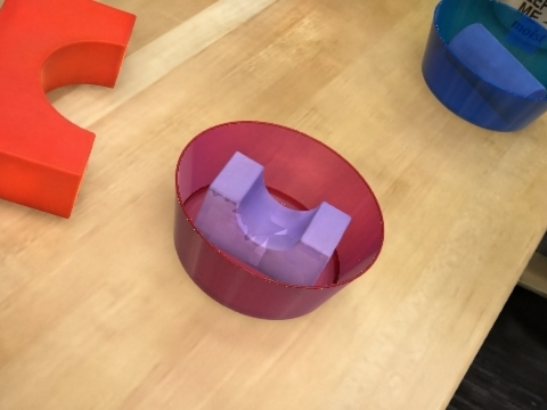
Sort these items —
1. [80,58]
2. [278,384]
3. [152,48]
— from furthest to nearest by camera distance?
1. [152,48]
2. [80,58]
3. [278,384]

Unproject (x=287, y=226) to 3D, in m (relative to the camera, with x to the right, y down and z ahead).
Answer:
(0.008, 0.012, 0.523)

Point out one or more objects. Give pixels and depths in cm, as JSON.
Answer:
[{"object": "red arch block", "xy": [55, 50], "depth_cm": 53.8}, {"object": "purple block", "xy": [266, 235], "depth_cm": 51.6}]

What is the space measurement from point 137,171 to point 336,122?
0.161 meters

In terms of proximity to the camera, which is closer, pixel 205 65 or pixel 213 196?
pixel 213 196

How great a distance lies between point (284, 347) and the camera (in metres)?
0.496

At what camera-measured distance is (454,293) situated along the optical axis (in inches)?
22.42

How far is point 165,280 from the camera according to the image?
0.499 m

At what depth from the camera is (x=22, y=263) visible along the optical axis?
47.5cm

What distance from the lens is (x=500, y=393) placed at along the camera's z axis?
1.842 metres

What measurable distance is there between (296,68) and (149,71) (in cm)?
11.4

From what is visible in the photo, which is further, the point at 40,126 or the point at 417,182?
the point at 417,182

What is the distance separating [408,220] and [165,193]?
0.528 feet

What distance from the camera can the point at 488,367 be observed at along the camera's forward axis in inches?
73.81

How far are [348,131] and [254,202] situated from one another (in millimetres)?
143

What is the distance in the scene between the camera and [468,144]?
0.680 m

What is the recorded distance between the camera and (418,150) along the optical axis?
2.145 ft

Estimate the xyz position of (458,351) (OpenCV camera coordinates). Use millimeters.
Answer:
(107, 84, 538)
